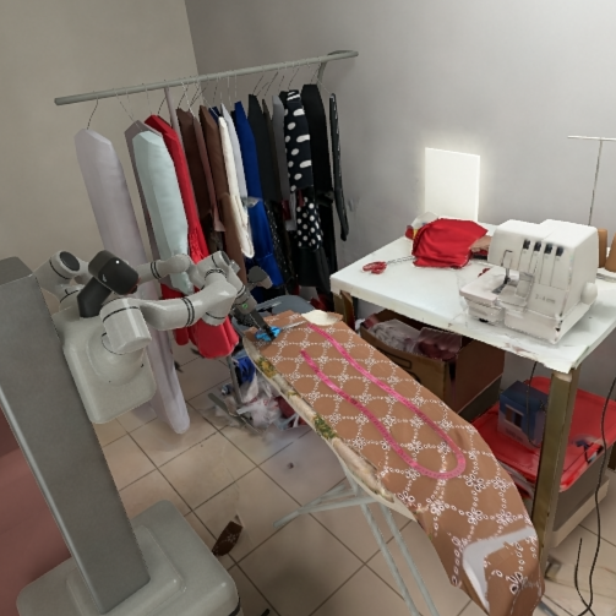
Could you figure out which of the spot at x=224, y=615 and the white garment @ x=225, y=142 is farther away?
Answer: white garment @ x=225, y=142
How far is the brown patterned fabric @ x=463, y=525 from me, looking through this camera? In m, please. Just the number.
Answer: 1.06
Now find how far the white overlock sewing machine @ x=541, y=304 is from the black garment @ x=308, y=263. In m, please. Just the number.
Answer: 1.31
Give me the range from the camera to the black garment @ x=308, y=263. In m, please. Just the number.
Answer: 2.51
Which is at less depth: the spot at x=310, y=60 or the white overlock sewing machine @ x=541, y=304?
Answer: white overlock sewing machine @ x=541, y=304
Report the depth value at the spot at x=165, y=82. In m, please. Just the number.
Answer: 1.89
